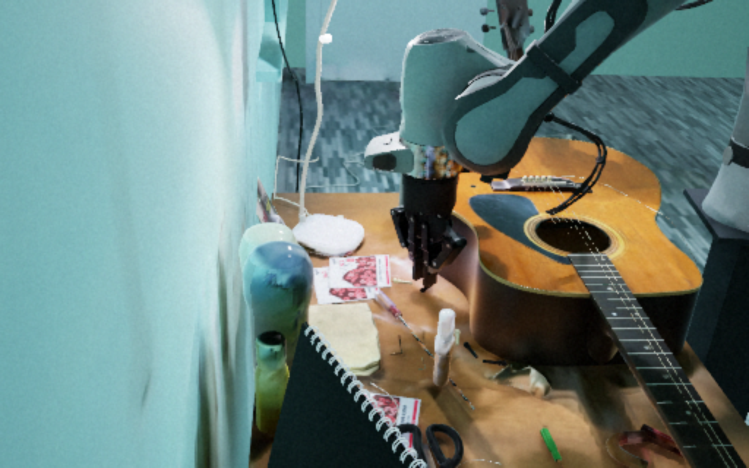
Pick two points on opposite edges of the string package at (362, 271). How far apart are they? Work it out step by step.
Actual span ≈ 9.2 cm
Edges: (329, 271), (390, 271)
Span in pixels = 390 - 329 = 61 px
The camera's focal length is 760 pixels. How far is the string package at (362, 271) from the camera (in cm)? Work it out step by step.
Depth = focal length · actual span / span in pixels = 760 · 9.2 / 61 = 114.6 cm
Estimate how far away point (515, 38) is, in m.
1.668
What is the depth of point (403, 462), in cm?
57.3
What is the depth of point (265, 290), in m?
0.801
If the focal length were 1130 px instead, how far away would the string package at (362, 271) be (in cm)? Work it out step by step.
Depth = focal length · actual span / span in pixels = 1130 · 9.2 / 61 = 170.4 cm
